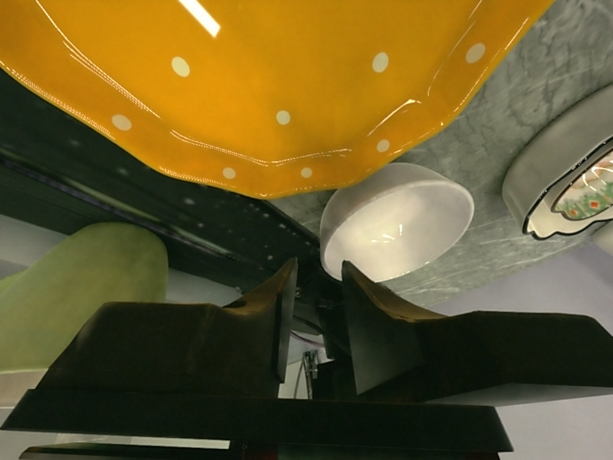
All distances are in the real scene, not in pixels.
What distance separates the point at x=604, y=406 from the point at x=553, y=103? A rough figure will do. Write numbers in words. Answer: forty-six centimetres
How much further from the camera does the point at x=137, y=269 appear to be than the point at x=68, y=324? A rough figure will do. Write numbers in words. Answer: four centimetres
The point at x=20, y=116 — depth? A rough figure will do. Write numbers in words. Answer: eleven centimetres
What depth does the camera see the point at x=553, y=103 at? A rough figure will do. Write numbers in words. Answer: fifteen centimetres
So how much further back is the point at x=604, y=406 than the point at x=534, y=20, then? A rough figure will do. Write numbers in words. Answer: twenty-three centimetres
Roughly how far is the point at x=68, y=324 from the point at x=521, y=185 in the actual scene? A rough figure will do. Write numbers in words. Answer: thirty-two centimetres
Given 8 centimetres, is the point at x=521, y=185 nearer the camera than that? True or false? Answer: false
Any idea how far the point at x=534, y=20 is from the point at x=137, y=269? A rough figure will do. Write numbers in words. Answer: twenty-three centimetres
